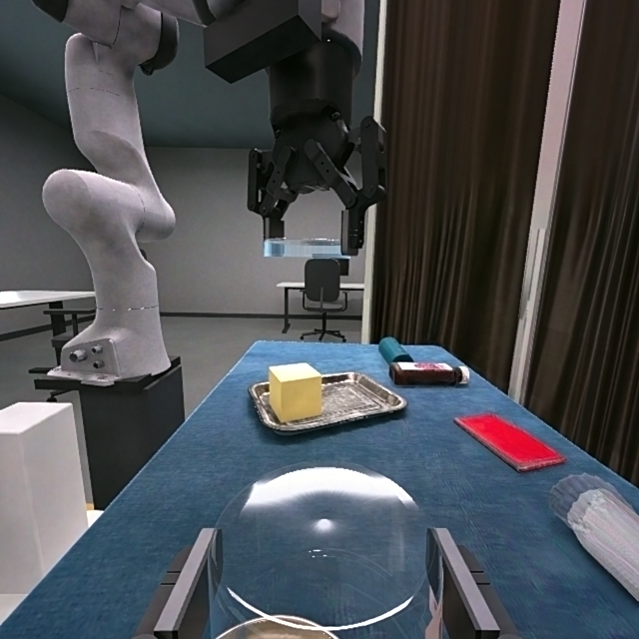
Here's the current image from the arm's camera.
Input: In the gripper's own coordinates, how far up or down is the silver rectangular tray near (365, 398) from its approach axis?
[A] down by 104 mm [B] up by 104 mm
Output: A
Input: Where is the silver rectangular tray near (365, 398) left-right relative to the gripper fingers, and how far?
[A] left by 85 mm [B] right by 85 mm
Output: B
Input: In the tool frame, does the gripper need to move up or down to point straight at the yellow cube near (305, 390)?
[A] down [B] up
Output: A
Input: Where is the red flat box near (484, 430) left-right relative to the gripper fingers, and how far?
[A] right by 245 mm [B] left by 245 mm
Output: A
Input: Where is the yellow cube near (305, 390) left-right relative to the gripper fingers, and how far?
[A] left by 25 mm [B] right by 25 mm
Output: A
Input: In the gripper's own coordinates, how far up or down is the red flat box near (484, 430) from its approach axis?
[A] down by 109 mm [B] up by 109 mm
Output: A
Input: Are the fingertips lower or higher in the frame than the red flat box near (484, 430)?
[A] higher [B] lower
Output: B
